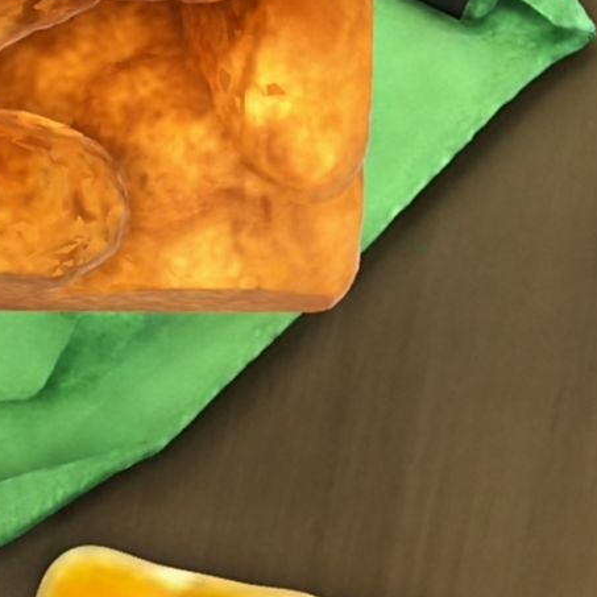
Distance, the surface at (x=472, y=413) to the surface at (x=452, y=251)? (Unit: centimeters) 3.4
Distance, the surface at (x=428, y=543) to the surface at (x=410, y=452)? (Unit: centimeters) 1.9
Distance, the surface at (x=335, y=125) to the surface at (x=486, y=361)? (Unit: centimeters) 16.7
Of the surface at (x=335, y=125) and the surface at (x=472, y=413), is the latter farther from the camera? yes
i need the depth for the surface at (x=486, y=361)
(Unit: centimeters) 104.6
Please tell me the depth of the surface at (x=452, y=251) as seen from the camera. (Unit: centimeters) 105.4
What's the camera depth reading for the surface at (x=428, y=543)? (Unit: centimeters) 103.4
